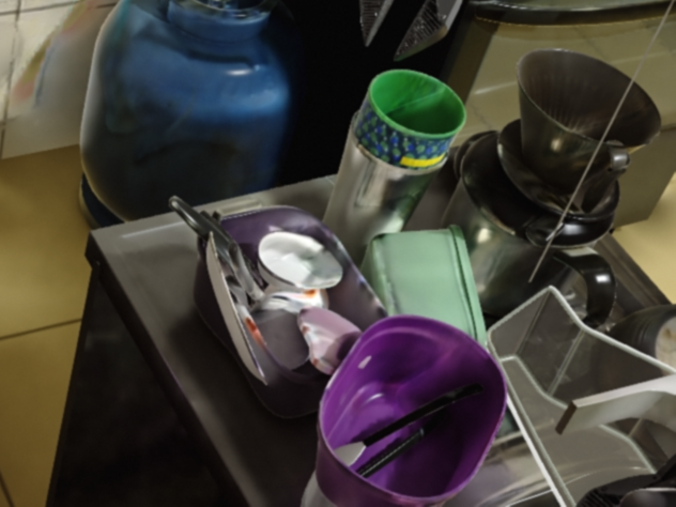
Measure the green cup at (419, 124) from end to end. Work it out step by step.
Actual span ≈ 9.1 cm
Edges: (364, 97), (453, 141)
Span in pixels = √((453 − 364)² + (141 − 97)²) = 99 px
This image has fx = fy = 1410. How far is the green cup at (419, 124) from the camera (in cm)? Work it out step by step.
Depth = focal length × actual span / span in pixels = 1410 × 9.1 / 99 = 129.6 cm
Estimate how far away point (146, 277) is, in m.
1.334
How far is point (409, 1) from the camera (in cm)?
212.3
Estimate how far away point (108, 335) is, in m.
1.429
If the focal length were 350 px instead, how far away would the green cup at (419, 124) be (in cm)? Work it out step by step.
Depth = focal length × actual span / span in pixels = 350 × 9.1 / 99 = 32.2 cm
